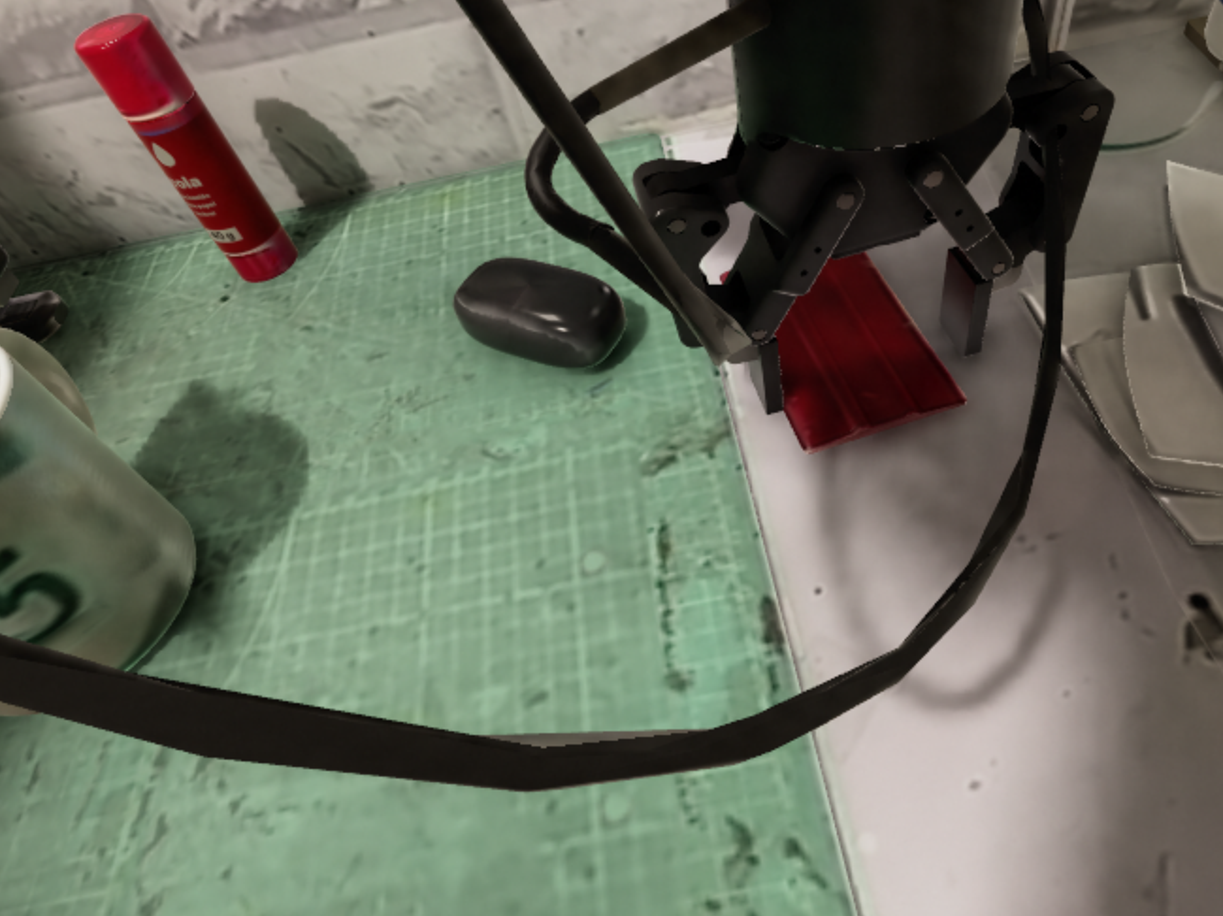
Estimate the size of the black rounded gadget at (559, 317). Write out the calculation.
Real size ≈ 7.0 cm
Opposite edges: (456, 291), (623, 333)
Size in the image = √((623 − 456)² + (333 − 291)²) = 172 px
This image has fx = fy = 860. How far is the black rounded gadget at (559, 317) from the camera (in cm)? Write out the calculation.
Distance from the camera = focal length × real size / size in the image = 860 × 7.0 / 172 = 35.0 cm
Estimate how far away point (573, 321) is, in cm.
32.3
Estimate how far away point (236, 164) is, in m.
0.38
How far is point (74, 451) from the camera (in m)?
0.26
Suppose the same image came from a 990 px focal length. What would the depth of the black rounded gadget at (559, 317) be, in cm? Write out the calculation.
Distance from the camera = focal length × real size / size in the image = 990 × 7.0 / 172 = 40.3 cm
